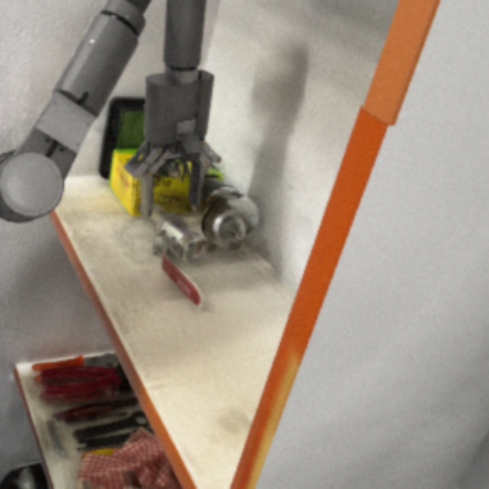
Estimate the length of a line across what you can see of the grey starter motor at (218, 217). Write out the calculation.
Physical size: about 8.4 cm
Edge pixels: (205, 236), (238, 190)
Apparent size = sqrt((238 - 205)^2 + (236 - 190)^2) = 57 px
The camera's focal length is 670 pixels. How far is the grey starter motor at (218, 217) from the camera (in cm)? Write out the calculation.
Depth = focal length * physical size / apparent size = 670 * 8.4 / 57 = 98.7 cm
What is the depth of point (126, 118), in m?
1.061
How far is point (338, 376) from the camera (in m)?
0.474
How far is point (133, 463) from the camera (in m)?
1.055
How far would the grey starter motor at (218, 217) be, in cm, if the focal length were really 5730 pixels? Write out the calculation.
Depth = focal length * physical size / apparent size = 5730 * 8.4 / 57 = 844.4 cm
